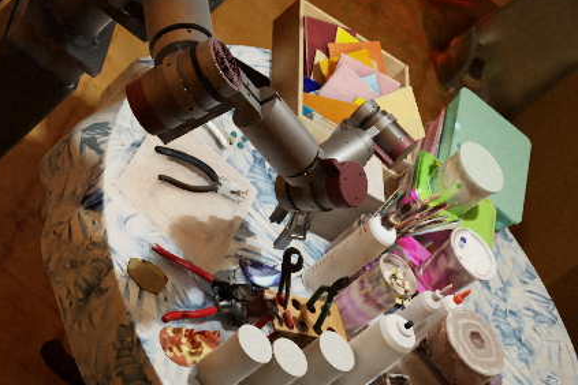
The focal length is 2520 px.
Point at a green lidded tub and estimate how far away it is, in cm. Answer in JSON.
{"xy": [476, 169], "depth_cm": 463.0}
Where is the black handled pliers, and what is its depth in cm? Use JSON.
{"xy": [226, 191], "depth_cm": 453.9}
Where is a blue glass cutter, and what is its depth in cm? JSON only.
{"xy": [268, 275], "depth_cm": 447.7}
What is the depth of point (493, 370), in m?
4.42
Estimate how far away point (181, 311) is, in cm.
426.1
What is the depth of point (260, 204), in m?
4.61
